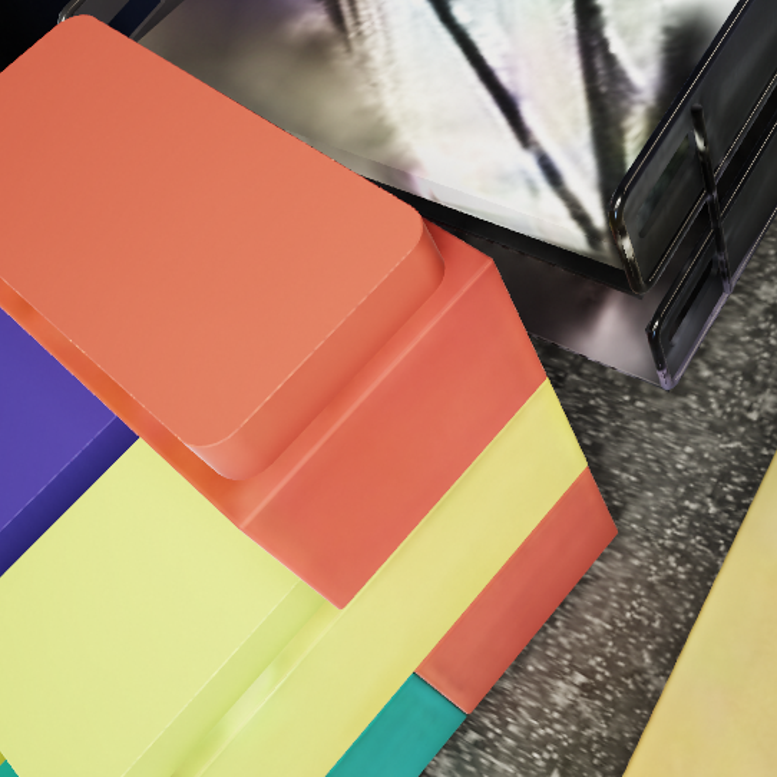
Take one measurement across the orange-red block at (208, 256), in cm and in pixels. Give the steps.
True size ≈ 20.3 cm
Opposite edges: (1, 73), (459, 477)
Apparent size = sqrt((459 - 1)^2 + (477 - 73)^2) = 611 px
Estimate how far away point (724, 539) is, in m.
0.442
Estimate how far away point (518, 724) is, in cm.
42.5
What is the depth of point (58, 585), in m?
0.327
